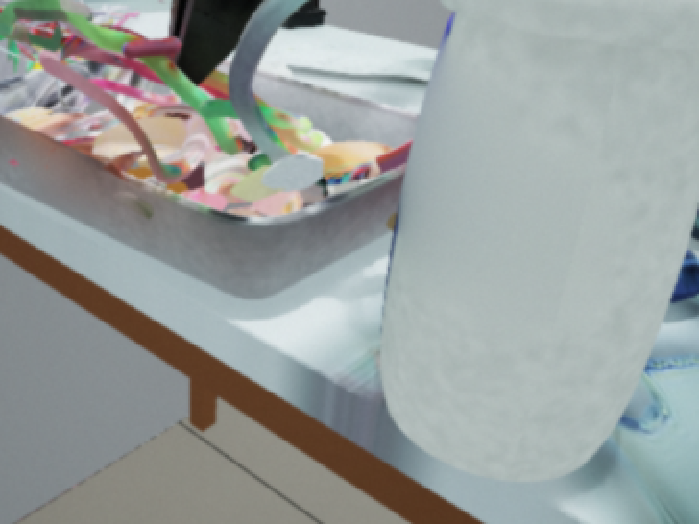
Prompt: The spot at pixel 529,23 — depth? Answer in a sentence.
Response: I'd estimate 159 millimeters.

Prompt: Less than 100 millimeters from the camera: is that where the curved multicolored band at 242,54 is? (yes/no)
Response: no

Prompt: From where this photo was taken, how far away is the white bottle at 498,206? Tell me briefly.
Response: Close to 177 millimeters.

